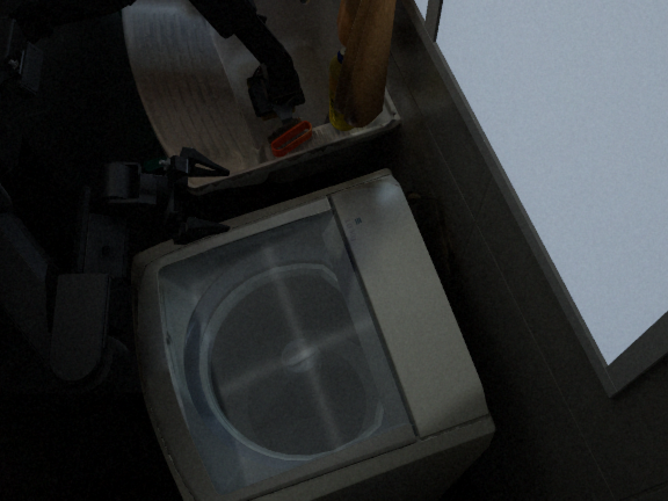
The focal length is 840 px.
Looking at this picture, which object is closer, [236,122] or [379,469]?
[379,469]

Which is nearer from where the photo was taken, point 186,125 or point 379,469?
point 379,469

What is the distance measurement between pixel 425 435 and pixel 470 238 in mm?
392

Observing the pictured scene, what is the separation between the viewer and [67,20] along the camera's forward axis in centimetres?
157.3

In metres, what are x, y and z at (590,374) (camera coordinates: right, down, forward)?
(0.387, 0.186, 1.264)

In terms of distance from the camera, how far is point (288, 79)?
177.2cm

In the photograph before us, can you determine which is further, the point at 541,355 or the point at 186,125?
the point at 186,125

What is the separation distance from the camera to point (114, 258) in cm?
132.8

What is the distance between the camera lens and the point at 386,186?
1.604m

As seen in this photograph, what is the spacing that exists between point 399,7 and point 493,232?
449mm

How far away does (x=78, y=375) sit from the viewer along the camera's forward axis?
122.9 cm

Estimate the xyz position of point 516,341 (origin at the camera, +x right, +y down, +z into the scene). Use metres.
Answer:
(0.338, 0.168, 1.551)

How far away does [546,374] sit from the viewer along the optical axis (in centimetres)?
145.3

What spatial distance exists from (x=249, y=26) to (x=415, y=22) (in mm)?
373

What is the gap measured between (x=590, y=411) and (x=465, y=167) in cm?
46.9

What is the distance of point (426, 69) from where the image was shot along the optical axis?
4.972 ft

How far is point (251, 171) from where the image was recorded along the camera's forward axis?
1737 mm

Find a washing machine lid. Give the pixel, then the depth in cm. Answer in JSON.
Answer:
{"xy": [236, 360], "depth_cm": 154.1}

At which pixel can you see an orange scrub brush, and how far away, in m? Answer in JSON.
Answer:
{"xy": [293, 130], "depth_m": 1.757}
